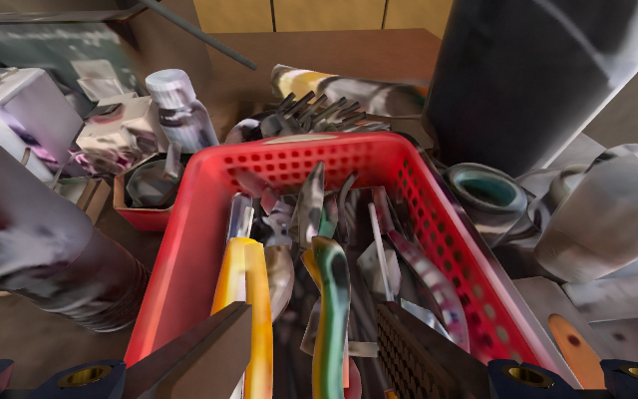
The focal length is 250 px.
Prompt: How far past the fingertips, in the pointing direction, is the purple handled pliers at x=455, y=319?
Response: That'd be 6.9 centimeters.

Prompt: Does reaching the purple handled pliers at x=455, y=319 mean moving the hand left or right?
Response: The answer is right.

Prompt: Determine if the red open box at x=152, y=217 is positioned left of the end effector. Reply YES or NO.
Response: YES

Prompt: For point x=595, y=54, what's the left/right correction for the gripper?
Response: About 21.6 centimeters right.

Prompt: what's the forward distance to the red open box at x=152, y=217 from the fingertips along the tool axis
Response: Roughly 13.2 centimeters.

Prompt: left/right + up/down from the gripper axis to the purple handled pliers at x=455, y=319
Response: It's 9.0 centimeters right and 1.8 centimeters down in the gripper's frame.

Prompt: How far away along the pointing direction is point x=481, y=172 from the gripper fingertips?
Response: Point x=481, y=172: 14.3 centimeters.

